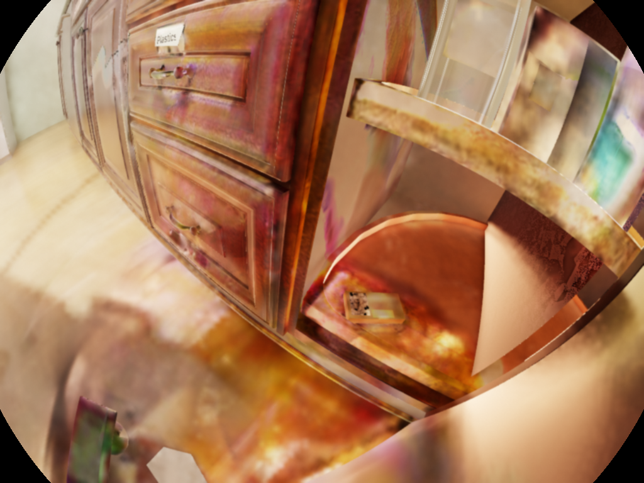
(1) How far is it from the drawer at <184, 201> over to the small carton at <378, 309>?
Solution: 32.9 centimetres.
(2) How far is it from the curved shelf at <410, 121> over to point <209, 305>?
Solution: 52.0 centimetres.
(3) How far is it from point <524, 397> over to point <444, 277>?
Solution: 36.9 centimetres.
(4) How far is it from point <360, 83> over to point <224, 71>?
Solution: 12.1 centimetres.
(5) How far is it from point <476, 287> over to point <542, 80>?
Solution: 42.4 centimetres.
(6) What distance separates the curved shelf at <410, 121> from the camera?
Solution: 15.4 centimetres.
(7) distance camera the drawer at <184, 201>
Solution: 33.0 centimetres.
